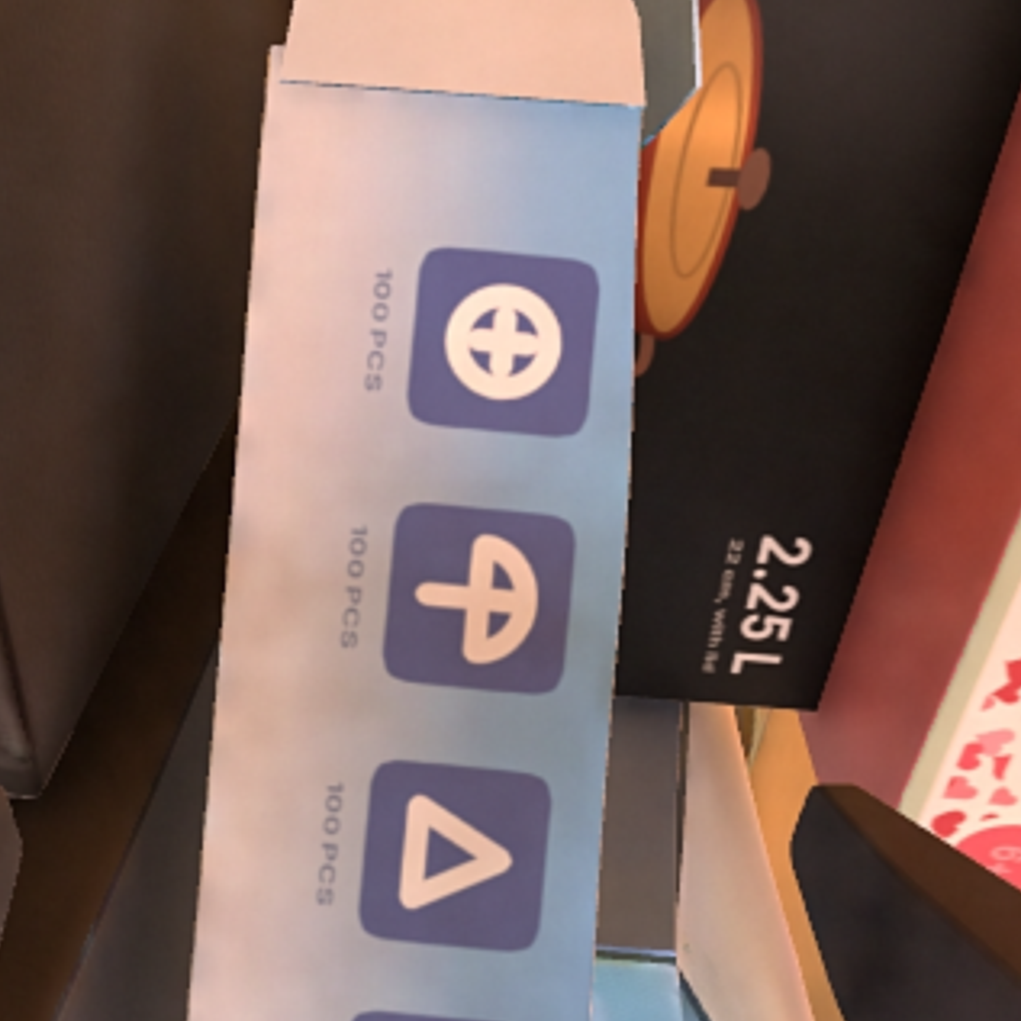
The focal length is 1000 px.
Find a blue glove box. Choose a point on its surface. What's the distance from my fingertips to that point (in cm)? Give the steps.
Where the fingertips would meet: at (407, 807), depth ≈ 9.8 cm
Blue glove box: at (478, 632), depth ≈ 15.1 cm
Ahead = object depth - fingertip depth = 15.1 - 9.8 = 5.3 cm
Right of the fingertips ≈ 1.3 cm
Down from the fingertips ≈ -1.3 cm
Distance = √(ahead² + right² + down²) = √(5.3² + 1.3² + (-1.3)²) = 5.6 cm
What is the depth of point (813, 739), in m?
0.37
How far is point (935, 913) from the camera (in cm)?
7.5
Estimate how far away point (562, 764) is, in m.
0.15
